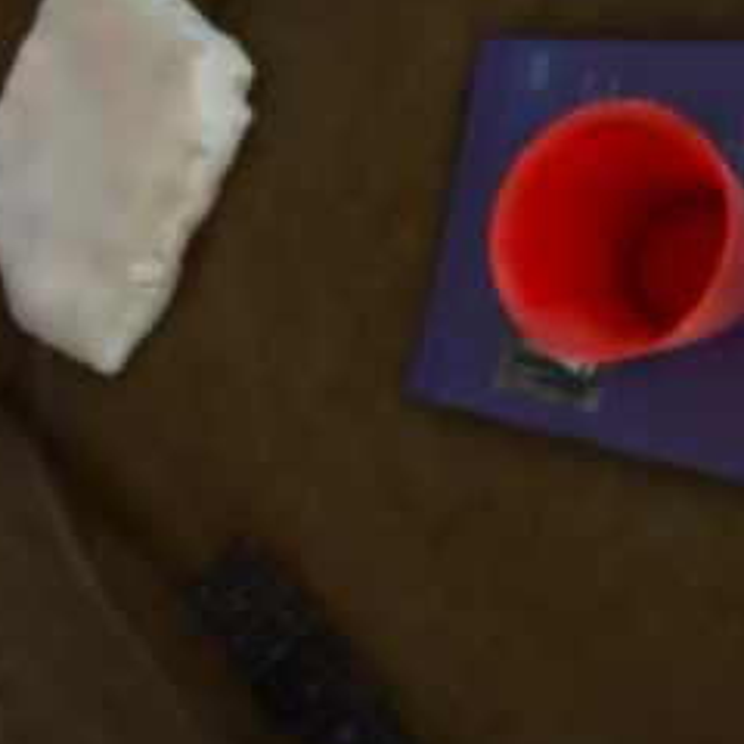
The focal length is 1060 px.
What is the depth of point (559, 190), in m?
0.362
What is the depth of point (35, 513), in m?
0.565
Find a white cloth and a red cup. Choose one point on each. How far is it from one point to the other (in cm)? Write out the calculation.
White cloth: at (116, 165), depth ≈ 54.7 cm
Red cup: at (624, 243), depth ≈ 40.2 cm
Gap in the image plane ≈ 23.6 cm
Depth gap = 54.7 - 40.2 = 14.5 cm
Total distance = sqrt(gap in the image plane^2 + depth gap^2) = sqrt(23.6^2 + 14.5^2) = 27.7 cm
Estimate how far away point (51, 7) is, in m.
0.552
